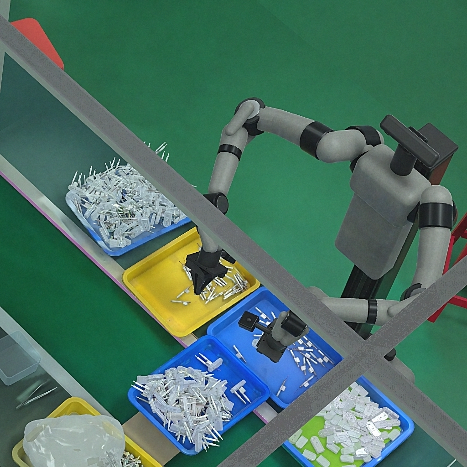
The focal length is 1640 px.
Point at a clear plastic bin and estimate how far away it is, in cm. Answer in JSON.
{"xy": [12, 370], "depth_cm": 429.6}
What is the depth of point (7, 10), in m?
4.252
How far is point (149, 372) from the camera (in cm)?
438.5
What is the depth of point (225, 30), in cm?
618.3
